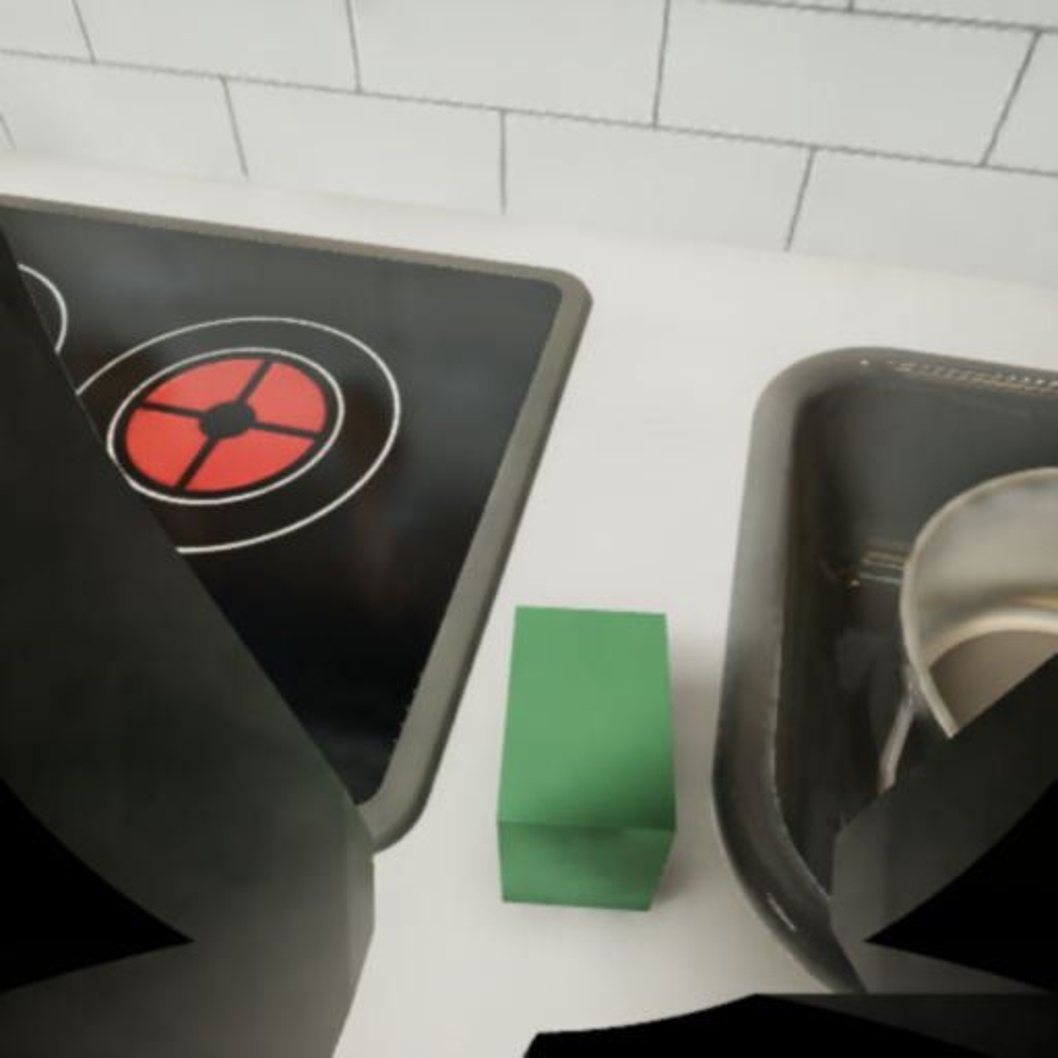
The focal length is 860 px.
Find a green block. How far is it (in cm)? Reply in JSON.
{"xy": [575, 784], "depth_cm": 12.9}
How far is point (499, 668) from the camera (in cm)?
18.5
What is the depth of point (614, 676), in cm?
14.1
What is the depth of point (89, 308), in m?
0.263
